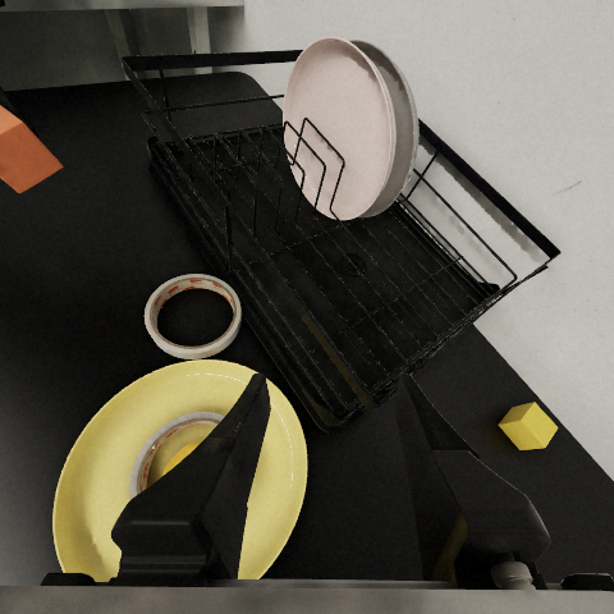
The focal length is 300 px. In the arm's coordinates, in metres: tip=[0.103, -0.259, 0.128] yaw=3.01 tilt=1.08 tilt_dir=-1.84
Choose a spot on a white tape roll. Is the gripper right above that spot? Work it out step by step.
White tape roll: at (141, 475)
Spot straight below the gripper: (284, 429)
Error right in the picture: about -0.109 m
Error up in the picture: about -0.038 m
Picture right, in the arm's axes = (cos(yaw), sin(yaw)) = (cos(3.01), sin(3.01)) = (-0.991, 0.131)
Picture up, in the arm's axes = (-sin(yaw), cos(yaw)) = (-0.131, -0.991)
Move = error right * picture right + error up * picture up = -0.109 * (-0.991, 0.131) + (-0.038) * (-0.131, -0.991) = (0.113, 0.023) m
Target = tip + move = (0.103, -0.259) + (0.113, 0.023) = (0.216, -0.236) m
Length of the move = sqrt(0.113^2 + 0.023^2) = 0.115 m
Lined up (within 0.02 m)? 0.115 >= 0.02, so no
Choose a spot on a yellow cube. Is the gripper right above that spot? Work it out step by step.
Yellow cube: at (522, 429)
Spot straight below the gripper: (284, 429)
Error right in the picture: about 0.255 m
Error up in the picture: about 0.003 m
Picture right, in the arm's axes = (cos(yaw), sin(yaw)) = (cos(3.01), sin(3.01)) = (-0.991, 0.131)
Picture up, in the arm's axes = (-sin(yaw), cos(yaw)) = (-0.131, -0.991)
Move = error right * picture right + error up * picture up = 0.255 * (-0.991, 0.131) + 0.003 * (-0.131, -0.991) = (-0.253, 0.030) m
Target = tip + move = (0.103, -0.259) + (-0.253, 0.030) = (-0.150, -0.229) m
Length of the move = sqrt((-0.253)^2 + 0.030^2) = 0.255 m
Lined up (within 0.02 m)? 0.255 >= 0.02, so no
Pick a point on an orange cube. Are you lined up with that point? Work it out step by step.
Orange cube: at (19, 154)
Spot straight below the gripper: (284, 429)
Error right in the picture: about -0.203 m
Error up in the picture: about 0.151 m
Picture right, in the arm's axes = (cos(yaw), sin(yaw)) = (cos(3.01), sin(3.01)) = (-0.991, 0.131)
Picture up, in the arm's axes = (-sin(yaw), cos(yaw)) = (-0.131, -0.991)
Move = error right * picture right + error up * picture up = -0.203 * (-0.991, 0.131) + 0.151 * (-0.131, -0.991) = (0.181, -0.176) m
Target = tip + move = (0.103, -0.259) + (0.181, -0.176) = (0.284, -0.435) m
Length of the move = sqrt(0.181^2 + (-0.176)^2) = 0.252 m
Lined up (within 0.02 m)? 0.252 >= 0.02, so no
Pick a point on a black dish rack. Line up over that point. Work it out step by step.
Black dish rack: at (284, 55)
Spot straight below the gripper: (284, 429)
Error right in the picture: about -0.042 m
Error up in the picture: about 0.428 m
Picture right, in the arm's axes = (cos(yaw), sin(yaw)) = (cos(3.01), sin(3.01)) = (-0.991, 0.131)
Picture up, in the arm's axes = (-sin(yaw), cos(yaw)) = (-0.131, -0.991)
Move = error right * picture right + error up * picture up = -0.042 * (-0.991, 0.131) + 0.428 * (-0.131, -0.991) = (-0.014, -0.430) m
Target = tip + move = (0.103, -0.259) + (-0.014, -0.430) = (0.089, -0.689) m
Length of the move = sqrt((-0.014)^2 + (-0.430)^2) = 0.430 m
Lined up already (within 0.02 m)? 0.430 >= 0.02, so no
